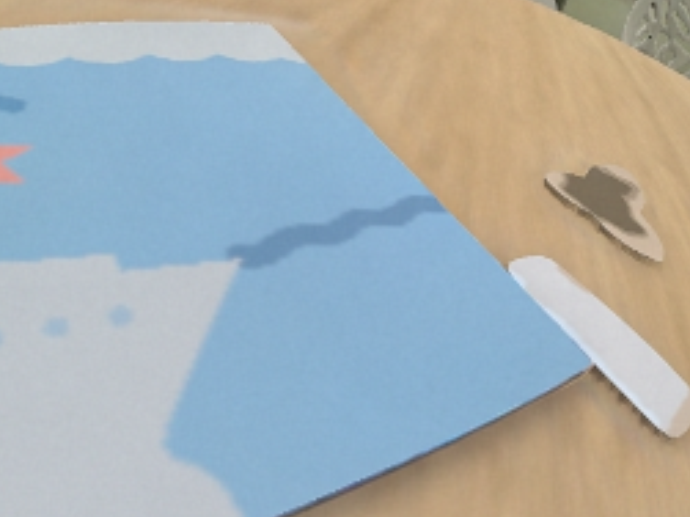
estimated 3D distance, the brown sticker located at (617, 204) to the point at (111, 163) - 198 millimeters
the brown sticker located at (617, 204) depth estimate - 233 millimeters
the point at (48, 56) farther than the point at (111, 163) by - 31 millimeters
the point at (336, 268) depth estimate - 151 millimeters
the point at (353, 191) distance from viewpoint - 179 millimeters
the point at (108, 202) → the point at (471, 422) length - 105 millimeters
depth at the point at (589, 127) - 302 millimeters
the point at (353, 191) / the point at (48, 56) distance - 123 millimeters
